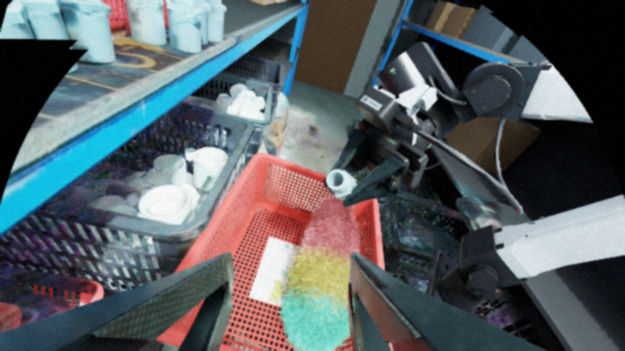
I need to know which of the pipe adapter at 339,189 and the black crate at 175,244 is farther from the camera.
The black crate
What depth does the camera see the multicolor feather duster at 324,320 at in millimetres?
Around 323 millimeters
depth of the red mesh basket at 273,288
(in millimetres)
Around 412 millimeters
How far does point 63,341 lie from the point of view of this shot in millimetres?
Around 36 millimeters
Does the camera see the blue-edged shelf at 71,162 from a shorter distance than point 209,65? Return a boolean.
True
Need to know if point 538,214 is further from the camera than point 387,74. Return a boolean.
True
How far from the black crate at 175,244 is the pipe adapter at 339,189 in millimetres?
Around 233 millimeters
